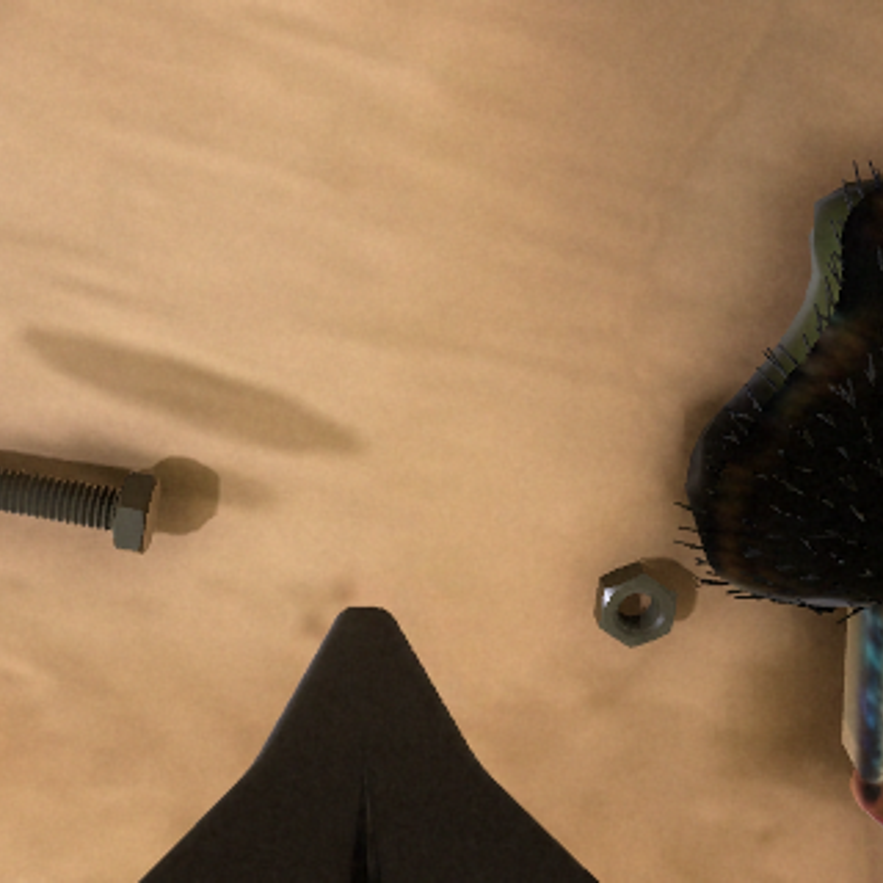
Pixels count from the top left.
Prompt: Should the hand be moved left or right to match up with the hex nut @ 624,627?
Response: Right

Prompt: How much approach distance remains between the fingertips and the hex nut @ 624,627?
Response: 4 cm

